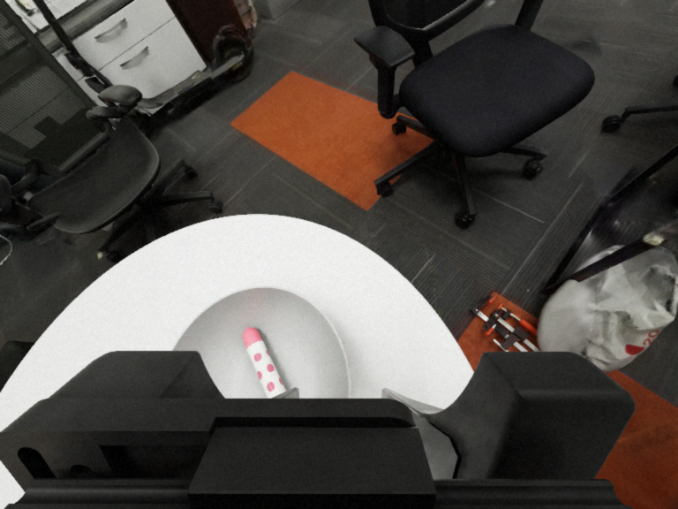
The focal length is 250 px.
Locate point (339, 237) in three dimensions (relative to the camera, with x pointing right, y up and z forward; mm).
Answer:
(1, 22, 320)

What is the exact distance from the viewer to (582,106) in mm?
1185

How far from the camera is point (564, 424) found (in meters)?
0.043

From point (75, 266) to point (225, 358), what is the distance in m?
1.825

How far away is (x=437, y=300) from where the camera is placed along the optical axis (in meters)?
0.969

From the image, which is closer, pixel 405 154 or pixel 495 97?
pixel 495 97

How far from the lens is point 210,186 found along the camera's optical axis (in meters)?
1.492

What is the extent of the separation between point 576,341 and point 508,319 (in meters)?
0.183

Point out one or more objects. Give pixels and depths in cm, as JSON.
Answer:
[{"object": "screw clamps", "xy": [518, 332], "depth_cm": 84.6}, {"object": "mesh office chair", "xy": [86, 193], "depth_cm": 99.7}, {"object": "polka dot tube", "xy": [273, 380], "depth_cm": 24.1}]

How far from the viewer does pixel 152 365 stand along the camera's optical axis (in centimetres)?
4.7

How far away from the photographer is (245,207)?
1.368 metres

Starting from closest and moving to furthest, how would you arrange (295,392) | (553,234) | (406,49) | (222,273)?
(295,392)
(222,273)
(406,49)
(553,234)

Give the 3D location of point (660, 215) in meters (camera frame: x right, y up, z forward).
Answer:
(1.174, 0.143, 0.927)

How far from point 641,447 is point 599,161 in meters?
1.019

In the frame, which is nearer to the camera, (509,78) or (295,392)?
(295,392)

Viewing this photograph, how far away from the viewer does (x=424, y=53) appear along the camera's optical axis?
3.037 ft

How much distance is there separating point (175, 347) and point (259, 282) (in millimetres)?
112

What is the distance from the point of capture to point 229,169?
1.521m
